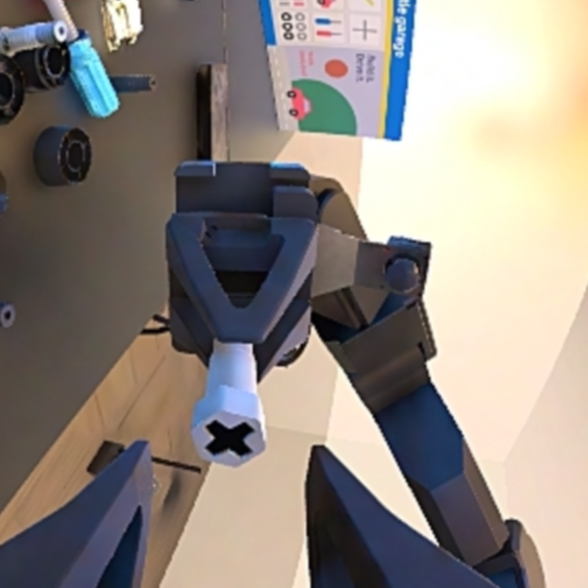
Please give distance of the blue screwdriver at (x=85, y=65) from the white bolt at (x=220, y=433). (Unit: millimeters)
308 millimeters.
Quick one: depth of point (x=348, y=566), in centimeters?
6.7 centimeters.
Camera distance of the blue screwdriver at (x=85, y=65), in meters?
0.304 meters.
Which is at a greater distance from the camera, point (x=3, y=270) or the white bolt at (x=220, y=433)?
Point (x=3, y=270).
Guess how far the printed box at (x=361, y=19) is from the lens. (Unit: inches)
33.1 inches.
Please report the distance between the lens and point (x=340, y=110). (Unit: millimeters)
1074 millimeters.
